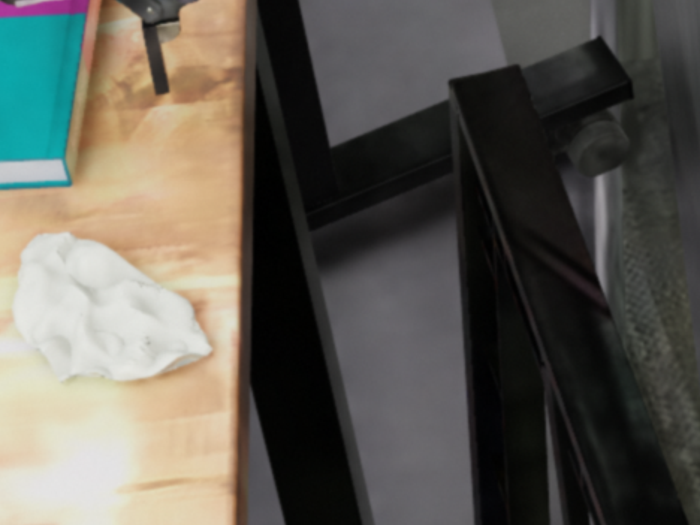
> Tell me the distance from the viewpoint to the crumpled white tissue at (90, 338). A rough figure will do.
about 1.9 m
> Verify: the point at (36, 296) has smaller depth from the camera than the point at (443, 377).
yes
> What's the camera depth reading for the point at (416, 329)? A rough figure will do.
about 3.2 m
